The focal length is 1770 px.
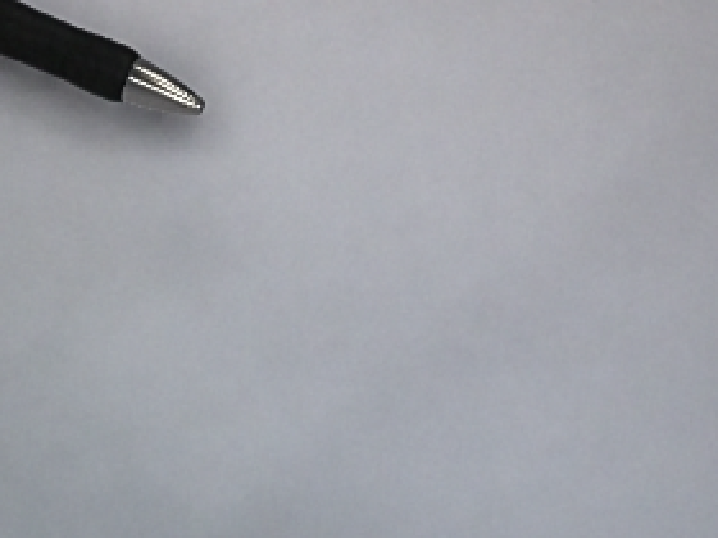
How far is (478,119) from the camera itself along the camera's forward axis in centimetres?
36.0

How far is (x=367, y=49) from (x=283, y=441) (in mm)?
84

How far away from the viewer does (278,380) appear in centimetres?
33.7

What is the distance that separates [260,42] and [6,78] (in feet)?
0.171

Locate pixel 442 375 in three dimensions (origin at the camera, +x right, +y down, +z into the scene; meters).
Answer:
(0.016, 0.020, 0.341)

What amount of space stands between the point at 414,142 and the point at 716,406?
0.255 ft

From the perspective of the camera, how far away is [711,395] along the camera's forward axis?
34.6cm

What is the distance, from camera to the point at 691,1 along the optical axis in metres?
0.375

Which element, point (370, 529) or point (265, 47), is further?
point (265, 47)

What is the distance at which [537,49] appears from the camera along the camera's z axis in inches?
14.45

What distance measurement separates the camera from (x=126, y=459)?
1.075ft

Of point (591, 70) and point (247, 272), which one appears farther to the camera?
point (591, 70)

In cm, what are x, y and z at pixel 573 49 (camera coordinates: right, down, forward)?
(4.3, -4.5, 36.8)

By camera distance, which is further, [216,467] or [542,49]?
[542,49]

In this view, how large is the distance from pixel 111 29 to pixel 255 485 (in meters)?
0.099

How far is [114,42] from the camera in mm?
345

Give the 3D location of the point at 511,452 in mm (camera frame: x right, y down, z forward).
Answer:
(29, 35, 337)

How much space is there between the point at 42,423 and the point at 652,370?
11.7 centimetres

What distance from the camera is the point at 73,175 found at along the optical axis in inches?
13.61

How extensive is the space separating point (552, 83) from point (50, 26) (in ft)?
0.335

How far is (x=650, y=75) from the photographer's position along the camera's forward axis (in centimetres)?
36.8
